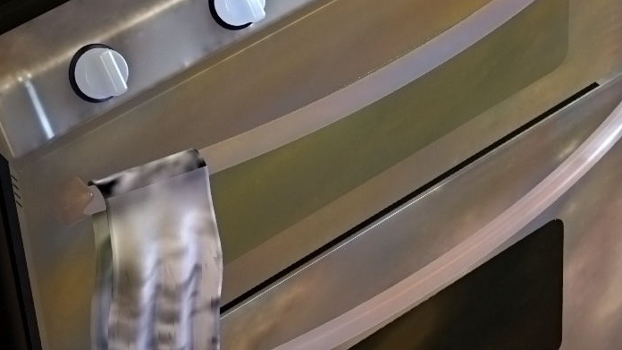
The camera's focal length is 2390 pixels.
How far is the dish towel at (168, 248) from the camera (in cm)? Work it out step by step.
True span: about 10.8 cm
Opposite edges: (95, 250), (221, 248)
Span in pixels = sqrt((221 - 95)^2 + (250 - 248)^2) = 126 px
Distance from the camera = focal length * true span / span in pixels = 2390 * 10.8 / 126 = 204.9 cm
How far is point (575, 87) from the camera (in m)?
2.466
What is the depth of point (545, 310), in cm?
263.0
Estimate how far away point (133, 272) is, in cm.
203.6
